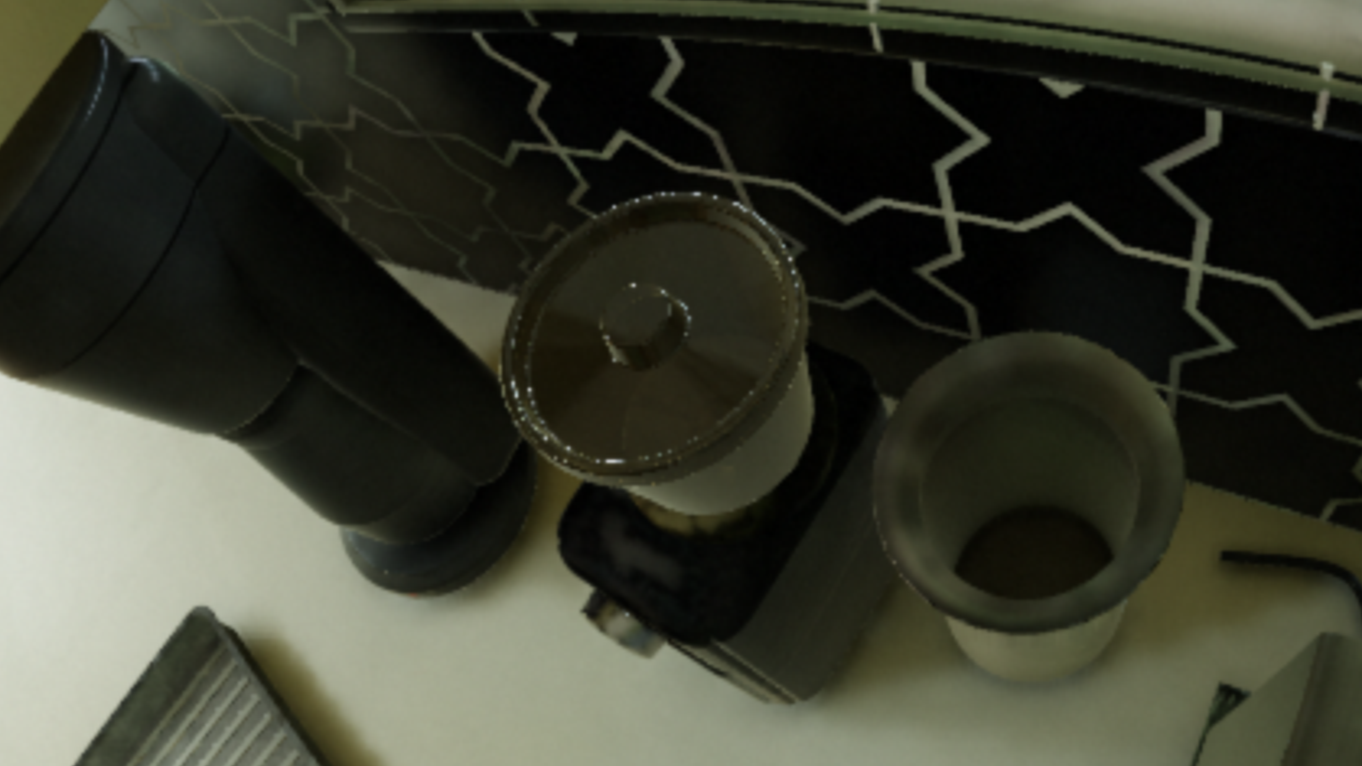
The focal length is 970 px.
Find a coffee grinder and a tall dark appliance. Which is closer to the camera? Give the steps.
Coffee grinder: pixel (702, 565), depth ≈ 41.7 cm
Tall dark appliance: pixel (402, 493), depth ≈ 61.1 cm
Comparison: 41.7 < 61.1
Answer: coffee grinder
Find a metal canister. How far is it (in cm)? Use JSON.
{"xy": [1080, 519], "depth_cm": 49.1}
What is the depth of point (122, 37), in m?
0.671
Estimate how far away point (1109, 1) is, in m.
0.259
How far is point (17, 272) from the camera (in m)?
0.367
